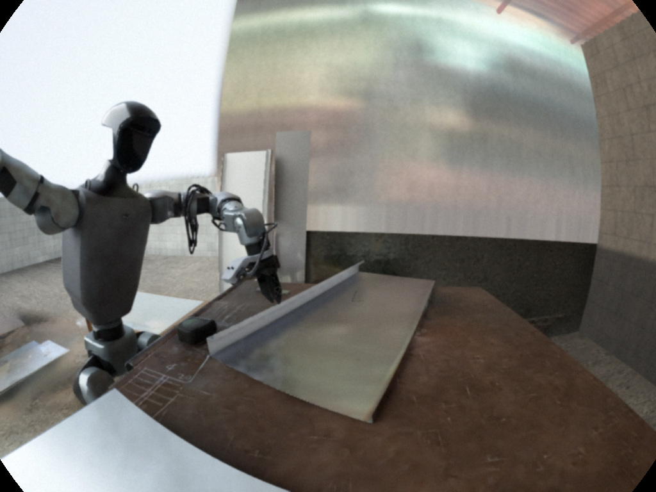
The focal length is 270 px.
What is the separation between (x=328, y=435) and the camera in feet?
0.994

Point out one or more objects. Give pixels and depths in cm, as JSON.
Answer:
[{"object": "black tape measure", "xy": [191, 332], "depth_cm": 49.8}, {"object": "silver metal panel", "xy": [354, 325], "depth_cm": 64.8}]

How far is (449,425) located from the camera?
0.989ft

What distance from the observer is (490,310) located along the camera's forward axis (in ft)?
2.317

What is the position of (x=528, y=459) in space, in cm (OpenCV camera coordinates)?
(26.0, 27.8, 20.1)

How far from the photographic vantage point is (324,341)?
22.22 inches

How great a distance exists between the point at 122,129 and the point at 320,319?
2.074 feet

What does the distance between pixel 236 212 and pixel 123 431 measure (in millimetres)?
444

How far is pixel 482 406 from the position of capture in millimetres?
328

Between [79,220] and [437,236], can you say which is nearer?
[79,220]

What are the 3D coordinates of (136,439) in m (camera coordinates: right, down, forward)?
(-0.219, 0.221, 0.196)

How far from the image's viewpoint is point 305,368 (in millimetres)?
463

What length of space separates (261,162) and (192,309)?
1.128 meters

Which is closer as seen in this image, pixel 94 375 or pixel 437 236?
pixel 94 375

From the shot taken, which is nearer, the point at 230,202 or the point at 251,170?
the point at 230,202

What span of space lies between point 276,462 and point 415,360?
0.336 m

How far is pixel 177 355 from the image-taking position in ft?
1.516

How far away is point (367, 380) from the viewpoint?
427mm
